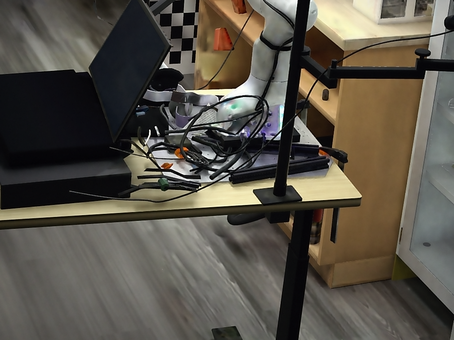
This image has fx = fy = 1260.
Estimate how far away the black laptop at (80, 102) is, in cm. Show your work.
Real span ≈ 43.5 cm
Endpoints: (1, 148), (167, 53)
Span in the image = √((167 - 1)² + (148 - 53)²) = 191 px
Distance = focal length · real span / span in the image = 1260 · 43.5 / 191 = 287.0 cm
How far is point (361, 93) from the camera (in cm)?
400.6
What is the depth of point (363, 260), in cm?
433.6
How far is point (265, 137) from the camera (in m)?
3.15
